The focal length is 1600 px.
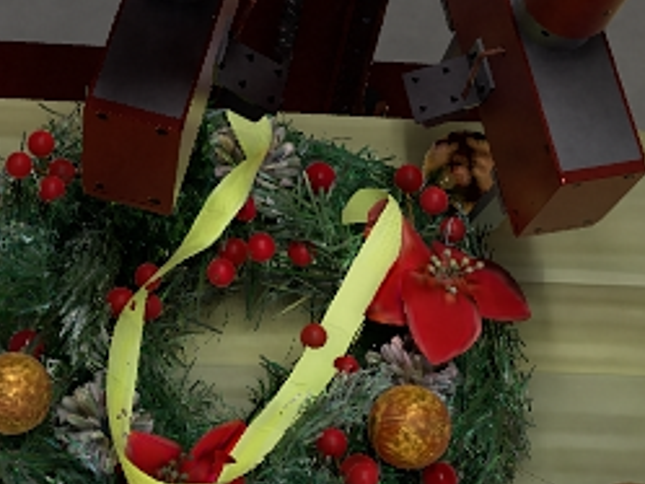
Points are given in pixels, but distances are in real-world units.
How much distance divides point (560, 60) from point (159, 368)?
251 millimetres

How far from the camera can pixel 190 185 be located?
33.47 inches

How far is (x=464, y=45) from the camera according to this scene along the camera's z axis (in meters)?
0.81

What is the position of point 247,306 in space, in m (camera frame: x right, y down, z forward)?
(-0.041, 0.035, 0.870)

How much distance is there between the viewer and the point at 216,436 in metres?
0.77

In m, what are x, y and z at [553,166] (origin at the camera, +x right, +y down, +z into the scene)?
(0.103, -0.034, 0.727)

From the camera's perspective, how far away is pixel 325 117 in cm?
95.7

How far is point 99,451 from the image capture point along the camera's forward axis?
75.8 centimetres

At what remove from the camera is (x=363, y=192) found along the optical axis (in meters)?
0.84

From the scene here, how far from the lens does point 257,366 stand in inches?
33.94

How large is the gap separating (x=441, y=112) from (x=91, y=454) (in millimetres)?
239

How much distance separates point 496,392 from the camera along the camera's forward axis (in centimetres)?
82.9
